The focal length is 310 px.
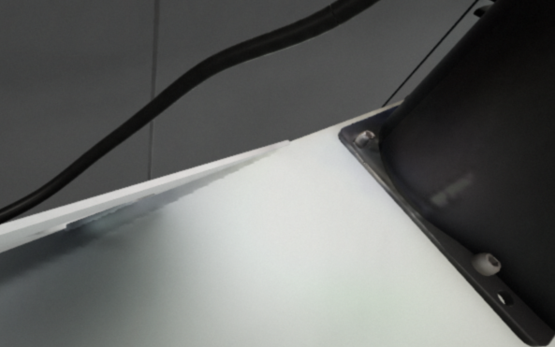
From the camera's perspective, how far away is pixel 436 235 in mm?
137

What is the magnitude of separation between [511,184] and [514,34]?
0.148 ft

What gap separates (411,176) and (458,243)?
0.095ft

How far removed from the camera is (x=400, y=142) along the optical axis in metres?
0.140

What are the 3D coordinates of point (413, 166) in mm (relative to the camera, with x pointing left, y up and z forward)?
(-48, 6, 135)

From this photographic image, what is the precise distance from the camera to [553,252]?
120 millimetres

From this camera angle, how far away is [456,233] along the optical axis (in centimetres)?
13.7

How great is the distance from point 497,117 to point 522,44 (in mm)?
21

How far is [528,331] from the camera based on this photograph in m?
0.128

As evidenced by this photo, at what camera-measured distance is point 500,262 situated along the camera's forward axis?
13.3 centimetres

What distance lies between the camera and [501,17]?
10.5cm

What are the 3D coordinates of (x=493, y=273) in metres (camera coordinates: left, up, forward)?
(-0.070, -0.031, 0.133)

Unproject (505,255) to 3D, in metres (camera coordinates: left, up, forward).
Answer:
(-0.072, -0.025, 0.130)

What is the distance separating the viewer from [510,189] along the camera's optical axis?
0.115 metres

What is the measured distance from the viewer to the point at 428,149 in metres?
0.128

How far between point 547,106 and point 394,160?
0.172 ft

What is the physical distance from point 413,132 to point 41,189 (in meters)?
0.147
